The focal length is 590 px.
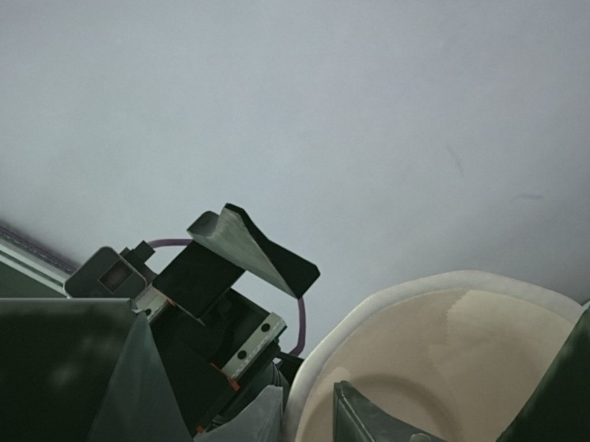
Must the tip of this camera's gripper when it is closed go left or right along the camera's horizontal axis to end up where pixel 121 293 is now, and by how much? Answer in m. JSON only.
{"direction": "left", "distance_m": 0.117}

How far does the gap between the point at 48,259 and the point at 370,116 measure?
0.499 m

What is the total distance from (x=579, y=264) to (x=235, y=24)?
496mm

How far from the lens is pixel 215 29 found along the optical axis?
637mm

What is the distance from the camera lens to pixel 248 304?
36.1 centimetres

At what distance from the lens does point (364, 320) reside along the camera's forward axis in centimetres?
12.2

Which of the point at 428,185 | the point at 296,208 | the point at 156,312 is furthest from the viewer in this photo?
the point at 296,208

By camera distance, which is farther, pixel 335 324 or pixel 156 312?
pixel 335 324

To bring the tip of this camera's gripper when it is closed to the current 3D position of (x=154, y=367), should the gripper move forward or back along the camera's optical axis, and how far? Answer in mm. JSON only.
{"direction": "back", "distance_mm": 101}

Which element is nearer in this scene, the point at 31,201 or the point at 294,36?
the point at 294,36

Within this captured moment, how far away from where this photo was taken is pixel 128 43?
0.660 meters

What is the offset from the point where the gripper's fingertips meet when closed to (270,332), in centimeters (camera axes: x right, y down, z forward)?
(-1.6, 2.8, 20.2)

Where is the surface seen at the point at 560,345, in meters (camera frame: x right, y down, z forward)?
(0.061, 0.029, 0.137)

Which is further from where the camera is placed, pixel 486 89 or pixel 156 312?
pixel 486 89

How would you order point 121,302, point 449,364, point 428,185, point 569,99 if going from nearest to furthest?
point 121,302 < point 449,364 < point 569,99 < point 428,185

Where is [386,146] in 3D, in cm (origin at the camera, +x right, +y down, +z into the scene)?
(10.5, -8.6, 67.8)

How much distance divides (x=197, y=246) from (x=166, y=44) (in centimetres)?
35.0

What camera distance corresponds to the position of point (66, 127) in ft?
2.394

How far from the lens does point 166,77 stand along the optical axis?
2.215 ft

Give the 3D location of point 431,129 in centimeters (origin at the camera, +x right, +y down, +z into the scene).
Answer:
(15.3, -10.2, 66.0)

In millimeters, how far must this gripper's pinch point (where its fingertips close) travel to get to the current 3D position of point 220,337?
229

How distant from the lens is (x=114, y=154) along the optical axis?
740mm

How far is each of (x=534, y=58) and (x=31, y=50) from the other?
555mm

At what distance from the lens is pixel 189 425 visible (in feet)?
0.988

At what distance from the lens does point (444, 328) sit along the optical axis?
0.522 ft

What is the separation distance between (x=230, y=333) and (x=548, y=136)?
454 millimetres

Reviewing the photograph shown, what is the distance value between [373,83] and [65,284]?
0.398 metres
